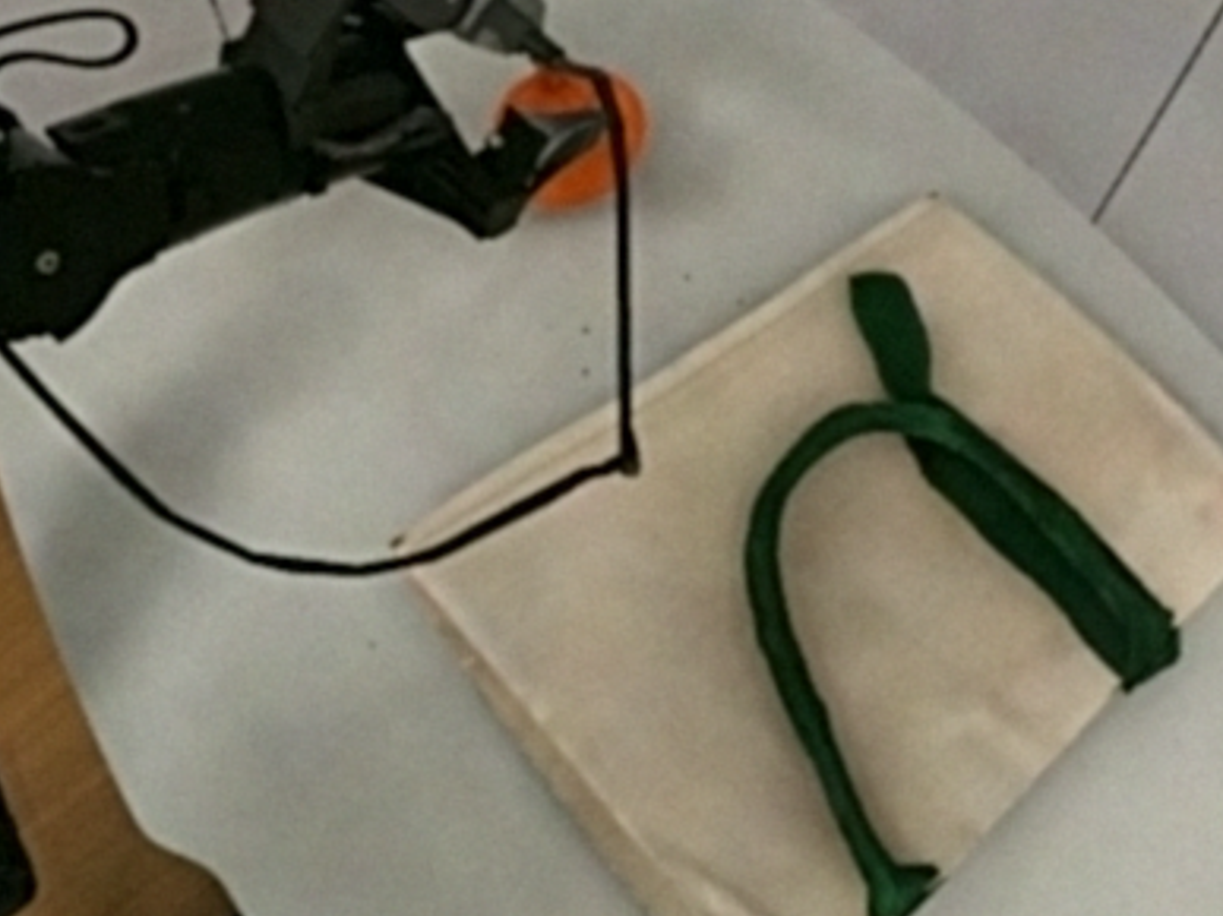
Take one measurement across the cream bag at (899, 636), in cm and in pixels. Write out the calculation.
Actual span: about 24.0 cm
Opposite edges: (662, 369), (1030, 785)
Span in the image = sqrt((1030 - 662)^2 + (785 - 369)^2) = 555 px
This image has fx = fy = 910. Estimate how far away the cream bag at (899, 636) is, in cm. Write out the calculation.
Distance from the camera = focal length * actual span / span in the image = 910 * 24.0 / 555 = 39.4 cm
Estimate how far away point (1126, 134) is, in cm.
43.5
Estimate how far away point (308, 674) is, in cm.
38.2
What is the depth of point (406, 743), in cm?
37.5
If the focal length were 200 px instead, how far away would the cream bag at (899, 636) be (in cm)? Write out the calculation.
Distance from the camera = focal length * actual span / span in the image = 200 * 24.0 / 555 = 8.6 cm
